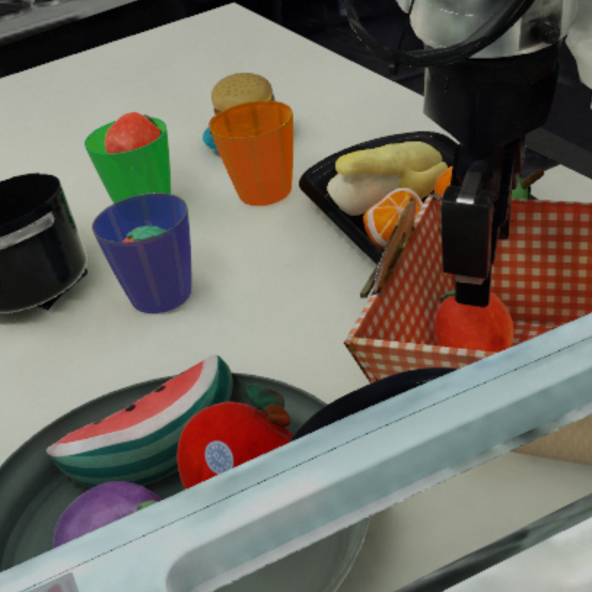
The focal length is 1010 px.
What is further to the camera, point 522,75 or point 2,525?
point 2,525

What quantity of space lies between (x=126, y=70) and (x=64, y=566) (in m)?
1.06

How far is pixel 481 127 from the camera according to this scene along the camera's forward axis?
0.55m

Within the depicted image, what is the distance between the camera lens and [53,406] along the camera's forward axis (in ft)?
2.49

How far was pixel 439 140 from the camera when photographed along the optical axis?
95.5 centimetres

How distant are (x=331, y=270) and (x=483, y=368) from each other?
45.9 centimetres

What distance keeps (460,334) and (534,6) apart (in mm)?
245

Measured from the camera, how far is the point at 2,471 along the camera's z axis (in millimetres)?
649

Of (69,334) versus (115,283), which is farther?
(115,283)

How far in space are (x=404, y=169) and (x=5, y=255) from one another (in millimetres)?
345

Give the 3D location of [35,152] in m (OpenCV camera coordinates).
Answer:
(-0.296, -0.163, 1.153)

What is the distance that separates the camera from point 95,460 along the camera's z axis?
63.8cm

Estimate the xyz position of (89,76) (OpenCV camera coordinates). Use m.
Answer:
(-0.270, -0.286, 1.329)

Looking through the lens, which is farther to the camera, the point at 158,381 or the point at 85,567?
the point at 158,381

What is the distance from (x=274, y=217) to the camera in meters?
0.94

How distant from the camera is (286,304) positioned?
2.699 ft

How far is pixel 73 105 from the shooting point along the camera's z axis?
1253 millimetres
